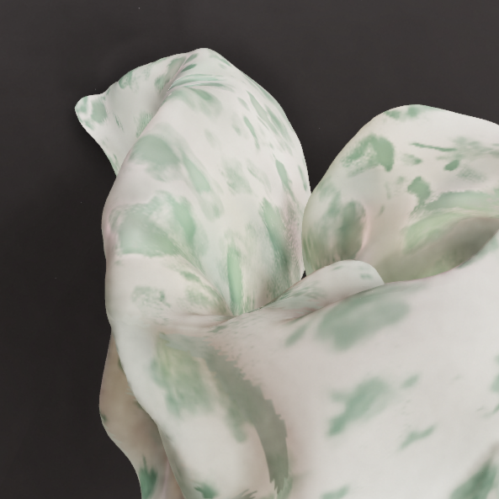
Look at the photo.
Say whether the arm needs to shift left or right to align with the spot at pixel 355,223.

Right.

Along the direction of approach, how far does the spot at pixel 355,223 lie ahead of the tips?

Roughly 2.3 in.

